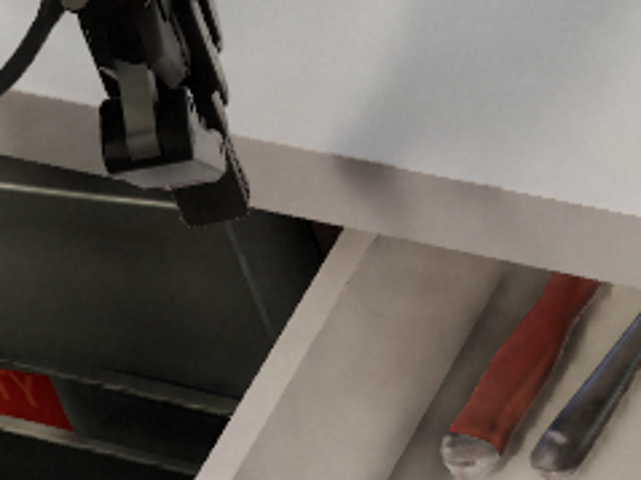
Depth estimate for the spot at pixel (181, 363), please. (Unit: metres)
1.57

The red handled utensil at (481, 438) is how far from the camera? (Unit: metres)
1.51

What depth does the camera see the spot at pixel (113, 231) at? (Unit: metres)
1.52

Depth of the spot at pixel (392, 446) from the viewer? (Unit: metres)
1.52

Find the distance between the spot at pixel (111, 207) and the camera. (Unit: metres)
1.51

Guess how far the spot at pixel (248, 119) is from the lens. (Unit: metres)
1.44

